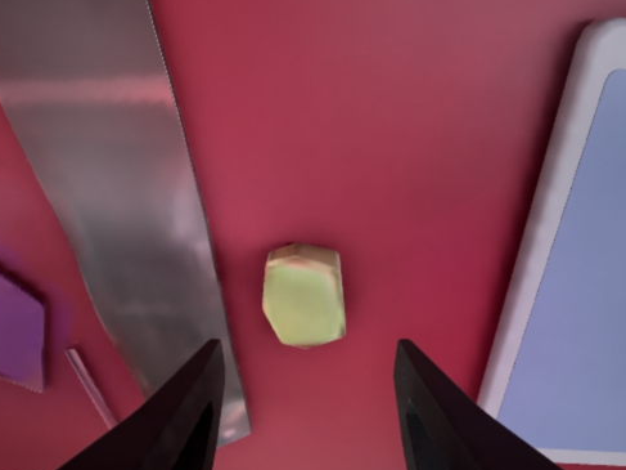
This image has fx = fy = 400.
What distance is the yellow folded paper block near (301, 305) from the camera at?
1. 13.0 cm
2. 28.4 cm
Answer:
1.
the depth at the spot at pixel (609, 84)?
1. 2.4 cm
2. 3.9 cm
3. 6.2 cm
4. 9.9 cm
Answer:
4.
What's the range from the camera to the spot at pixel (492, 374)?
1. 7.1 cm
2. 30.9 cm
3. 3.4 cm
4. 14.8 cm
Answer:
4.
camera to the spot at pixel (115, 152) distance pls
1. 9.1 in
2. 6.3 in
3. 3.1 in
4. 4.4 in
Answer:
4.
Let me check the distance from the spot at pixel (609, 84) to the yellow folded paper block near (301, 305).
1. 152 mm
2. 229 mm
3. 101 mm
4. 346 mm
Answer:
3.
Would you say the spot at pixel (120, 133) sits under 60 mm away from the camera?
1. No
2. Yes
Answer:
1.
